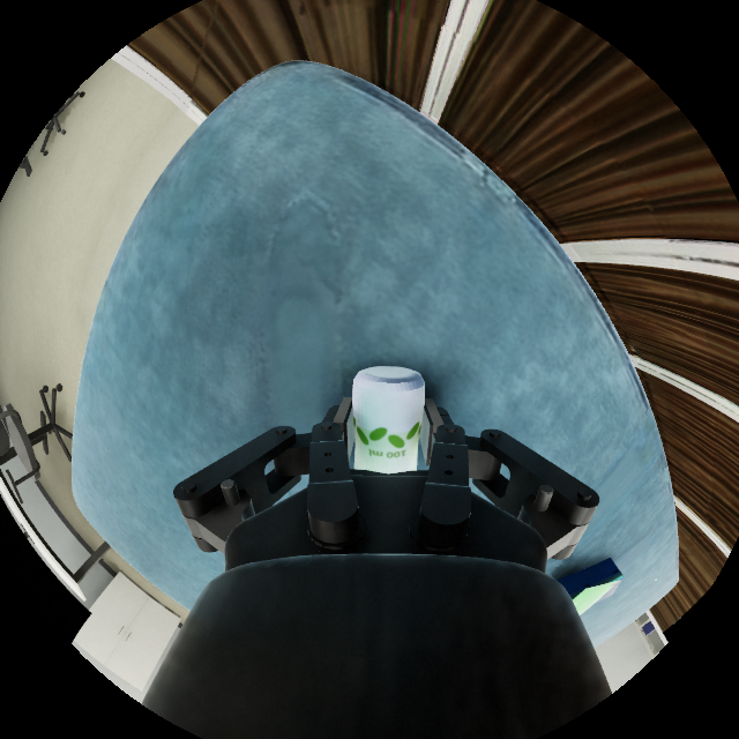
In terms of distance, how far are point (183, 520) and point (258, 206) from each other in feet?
0.945

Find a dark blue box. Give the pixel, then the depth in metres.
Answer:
(581, 577), 0.194 metres

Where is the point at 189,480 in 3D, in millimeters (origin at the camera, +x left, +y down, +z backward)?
(56, 35, -70)

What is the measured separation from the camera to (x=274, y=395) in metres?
0.167

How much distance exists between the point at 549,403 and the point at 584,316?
6.2cm

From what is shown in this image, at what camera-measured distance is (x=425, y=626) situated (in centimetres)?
1.8

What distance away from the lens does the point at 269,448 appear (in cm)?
9.7

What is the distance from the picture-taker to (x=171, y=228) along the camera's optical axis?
14.2 cm

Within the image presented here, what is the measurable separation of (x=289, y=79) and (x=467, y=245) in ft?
0.566

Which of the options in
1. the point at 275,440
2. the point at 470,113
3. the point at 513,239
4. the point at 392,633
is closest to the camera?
the point at 392,633

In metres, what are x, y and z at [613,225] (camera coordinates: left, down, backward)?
(-0.495, -0.291, -0.357)

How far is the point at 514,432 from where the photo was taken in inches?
6.44

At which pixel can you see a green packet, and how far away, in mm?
(582, 601), 162 mm

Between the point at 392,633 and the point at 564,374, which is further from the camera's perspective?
the point at 564,374

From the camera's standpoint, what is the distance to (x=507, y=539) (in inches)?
2.11

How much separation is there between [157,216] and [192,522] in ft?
0.661

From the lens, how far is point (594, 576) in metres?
0.187

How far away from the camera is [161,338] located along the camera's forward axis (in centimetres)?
16.3

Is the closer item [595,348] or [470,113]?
[595,348]
